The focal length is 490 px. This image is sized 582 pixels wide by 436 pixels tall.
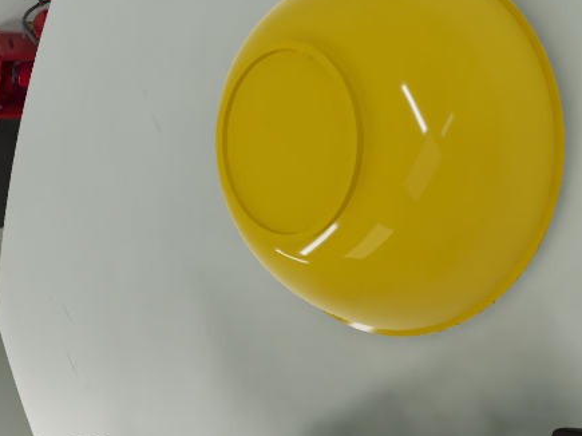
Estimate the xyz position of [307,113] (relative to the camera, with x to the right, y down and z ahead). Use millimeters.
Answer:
(5, -31, 144)

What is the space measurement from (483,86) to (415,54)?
21mm

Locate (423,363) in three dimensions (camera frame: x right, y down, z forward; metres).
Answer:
(0.051, 0.056, 0.178)

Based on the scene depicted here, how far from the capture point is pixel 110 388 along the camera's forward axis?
43.6 centimetres

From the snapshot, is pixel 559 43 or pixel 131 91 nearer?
pixel 559 43

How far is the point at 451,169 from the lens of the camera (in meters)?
0.126

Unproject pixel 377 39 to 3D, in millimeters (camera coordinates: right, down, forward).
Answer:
(24, -50, 129)

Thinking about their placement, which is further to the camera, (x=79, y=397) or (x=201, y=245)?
(x=79, y=397)

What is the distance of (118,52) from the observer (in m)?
0.341

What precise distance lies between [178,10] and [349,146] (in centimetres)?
19.9

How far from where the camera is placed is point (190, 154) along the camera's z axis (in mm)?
279

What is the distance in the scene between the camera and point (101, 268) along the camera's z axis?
0.406m

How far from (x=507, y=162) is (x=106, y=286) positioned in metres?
0.361

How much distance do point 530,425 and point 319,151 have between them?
0.390 feet

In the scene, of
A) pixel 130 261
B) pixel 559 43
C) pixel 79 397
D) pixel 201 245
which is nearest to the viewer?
pixel 559 43

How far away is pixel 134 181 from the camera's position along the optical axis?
0.337 metres

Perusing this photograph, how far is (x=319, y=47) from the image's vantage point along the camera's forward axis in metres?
0.139

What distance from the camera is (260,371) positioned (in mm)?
253

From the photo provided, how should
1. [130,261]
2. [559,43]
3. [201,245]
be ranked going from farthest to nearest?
[130,261], [201,245], [559,43]

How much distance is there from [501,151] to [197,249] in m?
0.198

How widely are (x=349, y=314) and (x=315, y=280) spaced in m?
0.024

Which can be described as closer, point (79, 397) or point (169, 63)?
point (169, 63)

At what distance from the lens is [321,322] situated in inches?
8.49
